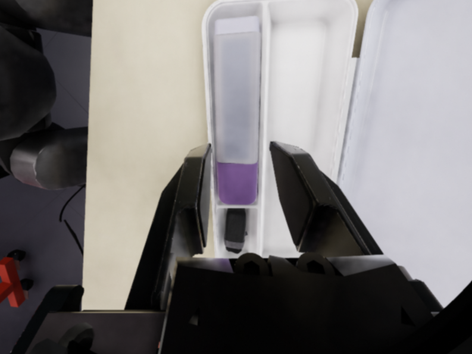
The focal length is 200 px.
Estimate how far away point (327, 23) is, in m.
0.12
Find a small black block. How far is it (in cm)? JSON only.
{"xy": [231, 238], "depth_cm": 15.8}
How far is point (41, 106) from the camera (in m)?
0.26
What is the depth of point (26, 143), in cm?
27.5
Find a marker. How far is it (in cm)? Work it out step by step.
Pixel: (230, 114)
Opposite edges: (237, 17), (237, 163)
Apparent span = 163 - 17 = 146 px
Real span: about 8.3 cm
Depth = focal length * real span / apparent span = 200 * 8.3 / 146 = 11.4 cm
